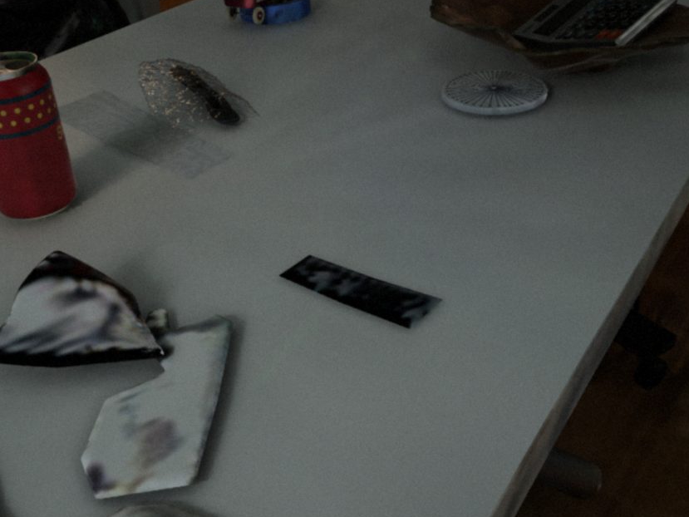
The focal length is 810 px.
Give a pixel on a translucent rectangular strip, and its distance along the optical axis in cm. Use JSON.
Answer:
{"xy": [122, 119], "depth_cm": 80.5}

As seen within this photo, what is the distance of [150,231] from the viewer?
0.62 m

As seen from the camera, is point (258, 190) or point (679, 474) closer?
point (258, 190)

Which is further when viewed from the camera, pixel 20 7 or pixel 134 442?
pixel 20 7

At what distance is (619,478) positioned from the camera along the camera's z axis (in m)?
1.32

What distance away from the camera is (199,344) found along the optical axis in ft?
1.59

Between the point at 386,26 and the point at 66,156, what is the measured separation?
20.08 inches

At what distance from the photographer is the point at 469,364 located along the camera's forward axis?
468mm

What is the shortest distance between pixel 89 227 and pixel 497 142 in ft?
1.16

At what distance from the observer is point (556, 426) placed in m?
0.45

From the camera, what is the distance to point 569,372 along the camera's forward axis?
1.501ft

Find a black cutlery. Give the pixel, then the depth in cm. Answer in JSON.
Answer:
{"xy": [170, 95], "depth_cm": 81.8}

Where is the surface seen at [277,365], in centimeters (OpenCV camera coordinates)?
(-4.0, 6.3, 47.7)

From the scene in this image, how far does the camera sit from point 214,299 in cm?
53.7

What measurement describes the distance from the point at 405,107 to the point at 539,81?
5.46 inches

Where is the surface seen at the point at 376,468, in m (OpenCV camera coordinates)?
(0.016, 0.105, 0.406)

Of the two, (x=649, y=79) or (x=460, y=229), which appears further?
(x=649, y=79)

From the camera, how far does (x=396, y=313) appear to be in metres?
0.51

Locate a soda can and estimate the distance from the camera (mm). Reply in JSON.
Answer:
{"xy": [21, 139], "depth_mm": 601}

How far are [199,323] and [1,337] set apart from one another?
0.12 m

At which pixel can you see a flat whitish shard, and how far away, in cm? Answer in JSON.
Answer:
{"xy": [144, 456], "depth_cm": 41.1}
